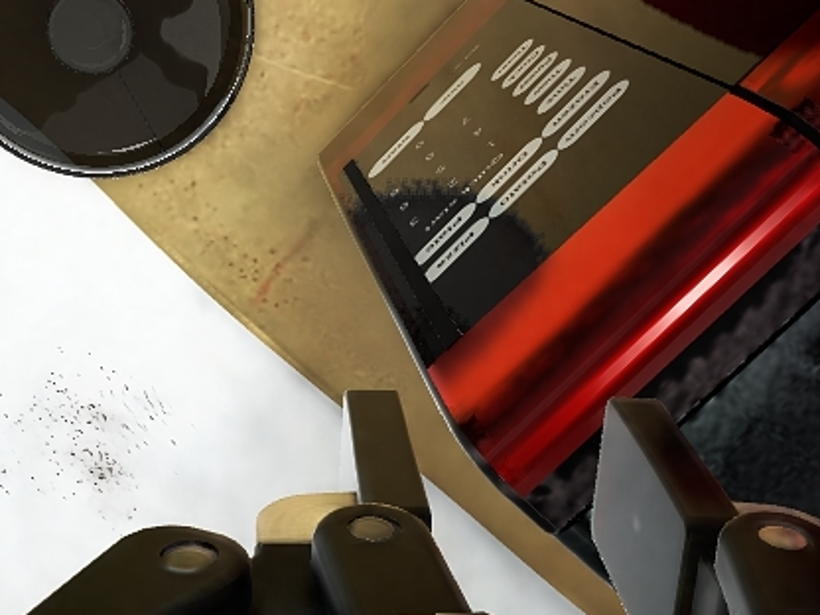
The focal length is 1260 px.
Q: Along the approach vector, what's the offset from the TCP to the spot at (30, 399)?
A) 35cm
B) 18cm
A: A)
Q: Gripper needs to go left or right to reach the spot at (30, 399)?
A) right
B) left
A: B)
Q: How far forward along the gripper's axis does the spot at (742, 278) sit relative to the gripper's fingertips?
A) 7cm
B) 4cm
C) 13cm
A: A)
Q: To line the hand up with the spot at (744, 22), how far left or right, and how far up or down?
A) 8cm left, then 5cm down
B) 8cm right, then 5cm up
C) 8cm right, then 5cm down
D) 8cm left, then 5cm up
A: B)
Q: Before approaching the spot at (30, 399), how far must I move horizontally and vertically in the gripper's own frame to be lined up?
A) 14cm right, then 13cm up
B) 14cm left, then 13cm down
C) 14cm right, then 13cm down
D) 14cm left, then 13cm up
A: B)
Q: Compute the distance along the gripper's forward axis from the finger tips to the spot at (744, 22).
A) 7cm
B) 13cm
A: B)
